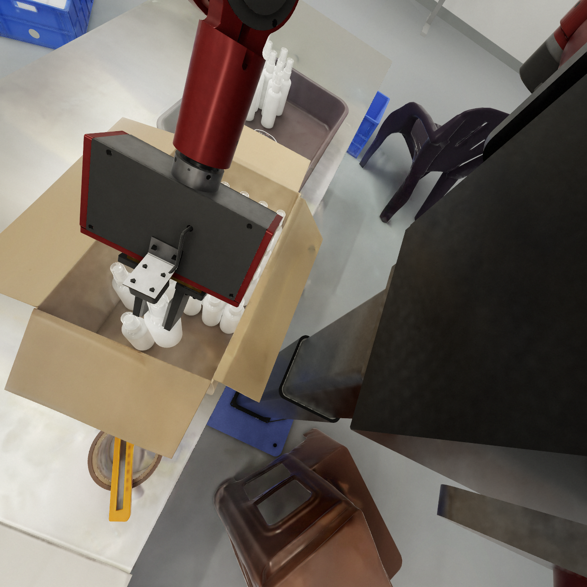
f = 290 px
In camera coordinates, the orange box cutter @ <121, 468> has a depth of 0.419 m.
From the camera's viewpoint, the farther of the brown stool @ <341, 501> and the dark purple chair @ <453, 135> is the dark purple chair.
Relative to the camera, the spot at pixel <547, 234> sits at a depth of 0.181 m.
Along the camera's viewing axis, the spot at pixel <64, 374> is 0.368 m out.
